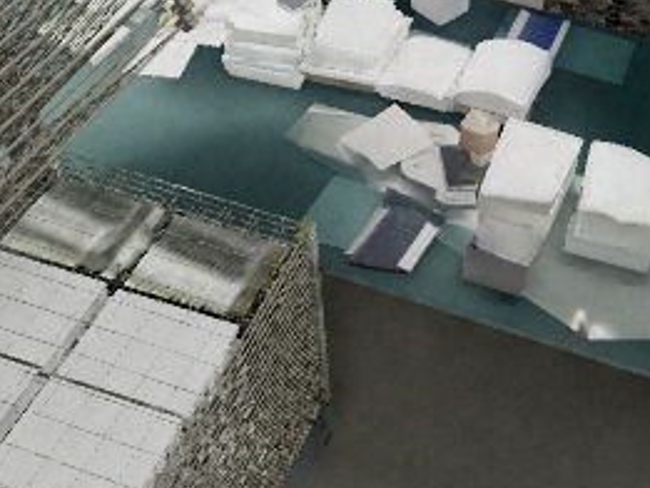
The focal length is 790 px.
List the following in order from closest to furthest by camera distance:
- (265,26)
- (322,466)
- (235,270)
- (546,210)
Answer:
(235,270)
(546,210)
(265,26)
(322,466)

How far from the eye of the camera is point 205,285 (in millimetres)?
1557

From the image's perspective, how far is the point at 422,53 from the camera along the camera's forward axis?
7.058ft

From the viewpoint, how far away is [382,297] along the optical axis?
8.729ft

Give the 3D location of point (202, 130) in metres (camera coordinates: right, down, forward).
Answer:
(-0.306, -0.294, 2.100)

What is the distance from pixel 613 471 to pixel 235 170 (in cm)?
136.8

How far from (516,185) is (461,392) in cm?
90.5

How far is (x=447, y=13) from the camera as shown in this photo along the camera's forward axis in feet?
7.669

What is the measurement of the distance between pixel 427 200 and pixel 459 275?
233 mm

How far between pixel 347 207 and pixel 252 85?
52.1 cm

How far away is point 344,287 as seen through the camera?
269.5 cm

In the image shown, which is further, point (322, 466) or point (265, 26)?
point (322, 466)

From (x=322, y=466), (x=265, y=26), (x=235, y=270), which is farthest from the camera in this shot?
(x=322, y=466)

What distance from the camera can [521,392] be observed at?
2409mm

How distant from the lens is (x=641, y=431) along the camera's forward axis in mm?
2297

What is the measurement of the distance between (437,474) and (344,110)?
1058mm

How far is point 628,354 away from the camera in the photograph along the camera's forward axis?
1.614 metres

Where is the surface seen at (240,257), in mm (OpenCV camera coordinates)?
(-159, 24, 1593)

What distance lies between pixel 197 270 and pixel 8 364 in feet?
1.123

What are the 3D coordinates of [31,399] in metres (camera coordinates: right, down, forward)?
(-0.481, 0.257, 1.461)

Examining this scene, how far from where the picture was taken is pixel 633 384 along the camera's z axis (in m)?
2.394

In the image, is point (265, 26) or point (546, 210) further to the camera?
point (265, 26)

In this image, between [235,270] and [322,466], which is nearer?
[235,270]
